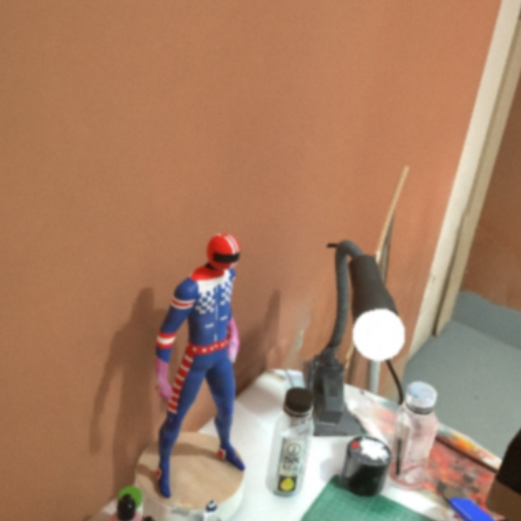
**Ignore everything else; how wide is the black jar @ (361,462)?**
60 millimeters

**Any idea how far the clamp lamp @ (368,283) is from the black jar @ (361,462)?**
230 millimeters

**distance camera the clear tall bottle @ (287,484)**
856 millimeters

